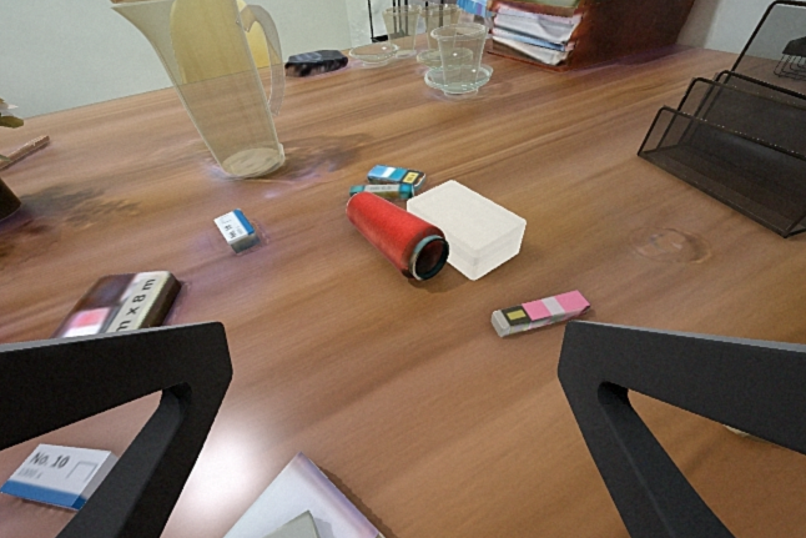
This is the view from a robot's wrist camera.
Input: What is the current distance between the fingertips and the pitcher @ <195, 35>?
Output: The fingertips are 42.3 cm from the pitcher @ <195, 35>.
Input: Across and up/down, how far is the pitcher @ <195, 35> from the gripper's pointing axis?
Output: The in-plane displacement from the gripper axis to the pitcher @ <195, 35> amounts to 20.1 cm to the left and 16.2 cm up.
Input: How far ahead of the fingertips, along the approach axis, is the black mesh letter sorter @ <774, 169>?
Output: About 24.6 cm along the axis.
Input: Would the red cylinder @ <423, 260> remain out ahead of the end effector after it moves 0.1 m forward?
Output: yes
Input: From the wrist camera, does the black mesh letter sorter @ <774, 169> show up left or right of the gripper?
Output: Going by the photo, right.
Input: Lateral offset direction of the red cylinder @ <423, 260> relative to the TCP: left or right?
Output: Hmm, right.
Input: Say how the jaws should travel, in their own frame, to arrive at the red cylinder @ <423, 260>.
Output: The fingertips will meet the red cylinder @ <423, 260> after a gripper-frame move of 2.4 cm to the right, 3.7 cm down and 21.1 cm forward.
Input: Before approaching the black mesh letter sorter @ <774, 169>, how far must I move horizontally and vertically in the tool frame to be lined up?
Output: The sideways and vertical offset from the gripper's axis to the black mesh letter sorter @ <774, 169> is 33.5 cm to the right and 3.6 cm up.
